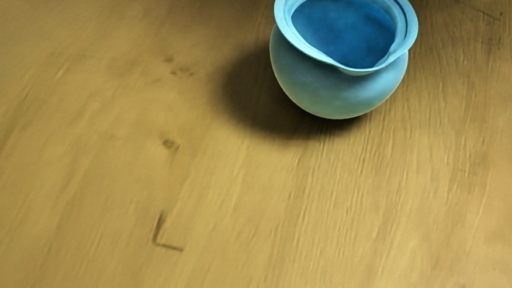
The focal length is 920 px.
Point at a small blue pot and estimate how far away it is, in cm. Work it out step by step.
Pixel: (339, 35)
Edges: (275, 23), (406, 65)
Size in the image = √((406 - 275)² + (65 - 23)²) = 138 px
True size ≈ 9.8 cm
Depth = focal length · true size / size in the image = 920 · 9.8 / 138 = 65.3 cm
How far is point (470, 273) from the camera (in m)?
0.59
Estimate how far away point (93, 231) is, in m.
0.58
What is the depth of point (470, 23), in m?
0.77
